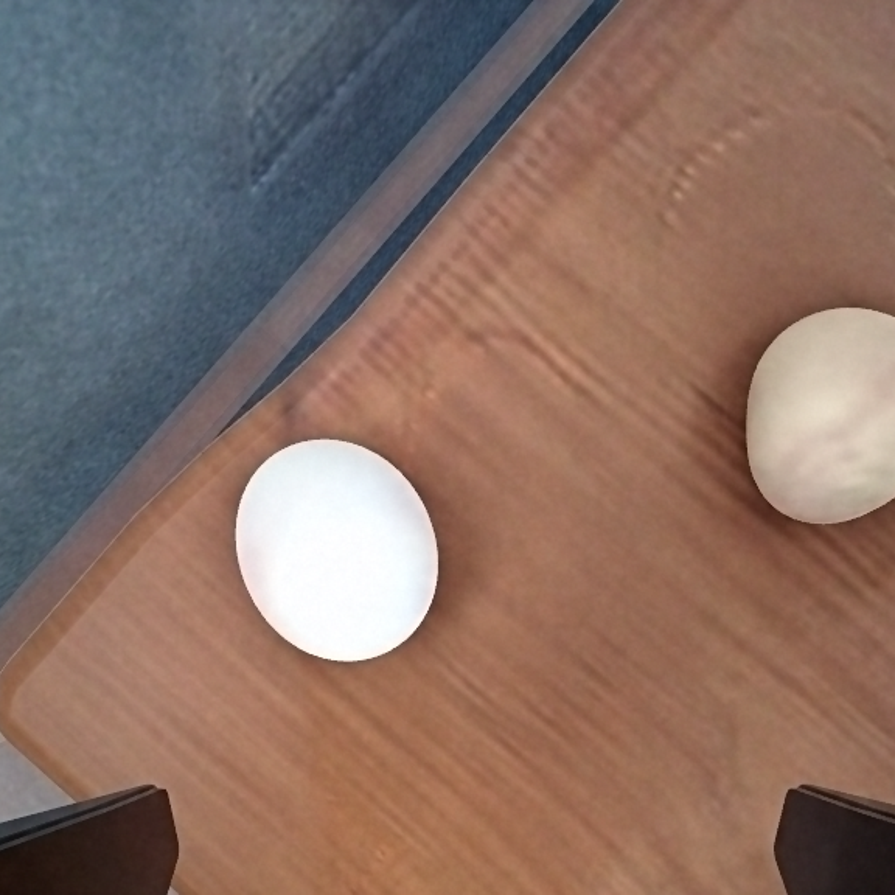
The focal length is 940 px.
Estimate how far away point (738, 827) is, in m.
0.23
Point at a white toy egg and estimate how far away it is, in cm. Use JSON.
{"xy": [355, 541], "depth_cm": 19.4}
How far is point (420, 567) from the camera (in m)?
0.20
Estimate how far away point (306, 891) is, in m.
0.23
